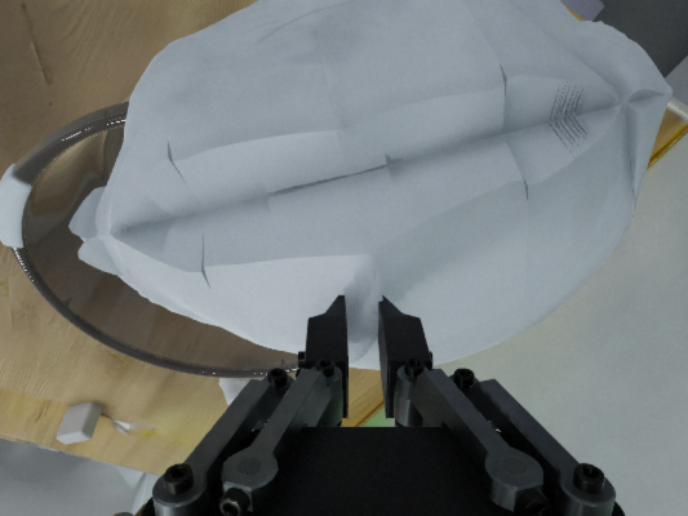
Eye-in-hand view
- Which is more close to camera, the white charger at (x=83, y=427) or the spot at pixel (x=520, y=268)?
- the spot at pixel (x=520, y=268)
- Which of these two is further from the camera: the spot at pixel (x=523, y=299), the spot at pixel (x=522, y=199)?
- the spot at pixel (x=523, y=299)
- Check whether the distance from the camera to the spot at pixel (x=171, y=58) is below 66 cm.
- yep
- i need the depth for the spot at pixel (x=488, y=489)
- 11.0 cm
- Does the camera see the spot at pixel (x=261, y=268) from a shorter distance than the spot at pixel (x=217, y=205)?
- yep
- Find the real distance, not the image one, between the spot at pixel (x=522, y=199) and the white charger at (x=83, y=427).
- 97.6 cm
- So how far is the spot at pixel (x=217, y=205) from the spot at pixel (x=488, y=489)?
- 18.2 cm
